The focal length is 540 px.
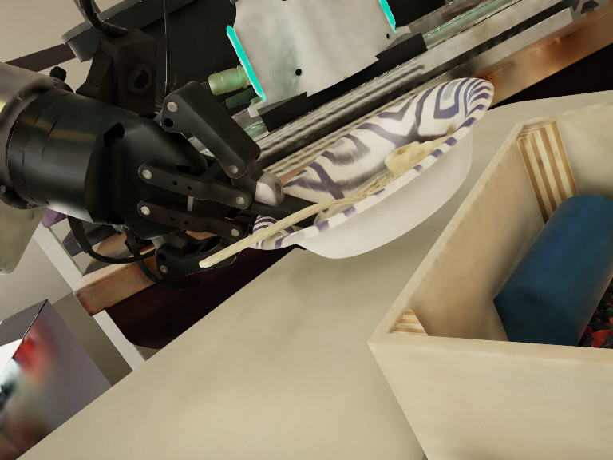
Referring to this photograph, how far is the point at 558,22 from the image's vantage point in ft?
1.65

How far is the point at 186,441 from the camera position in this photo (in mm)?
242

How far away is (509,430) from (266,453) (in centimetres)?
11.5

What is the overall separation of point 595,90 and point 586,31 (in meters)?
0.06

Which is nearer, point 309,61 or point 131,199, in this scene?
point 131,199

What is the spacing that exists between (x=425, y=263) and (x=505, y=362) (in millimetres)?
49

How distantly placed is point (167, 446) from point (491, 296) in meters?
0.16

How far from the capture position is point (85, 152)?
0.31 metres

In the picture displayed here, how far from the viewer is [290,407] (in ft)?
0.76

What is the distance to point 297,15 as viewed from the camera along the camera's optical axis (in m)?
0.49

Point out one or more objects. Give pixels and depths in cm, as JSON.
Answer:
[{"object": "beige fork", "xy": [346, 201], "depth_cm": 30.1}]

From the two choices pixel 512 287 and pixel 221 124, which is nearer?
pixel 512 287

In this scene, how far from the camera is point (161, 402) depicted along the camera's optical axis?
0.921 feet

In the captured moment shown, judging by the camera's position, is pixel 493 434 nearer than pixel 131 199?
Yes

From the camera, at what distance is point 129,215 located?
345 mm

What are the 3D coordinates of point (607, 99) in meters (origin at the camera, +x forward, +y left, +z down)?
(0.357, -0.199, -0.086)

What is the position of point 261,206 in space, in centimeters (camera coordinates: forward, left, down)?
(31.7, 2.6, -1.4)

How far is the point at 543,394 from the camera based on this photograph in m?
0.11
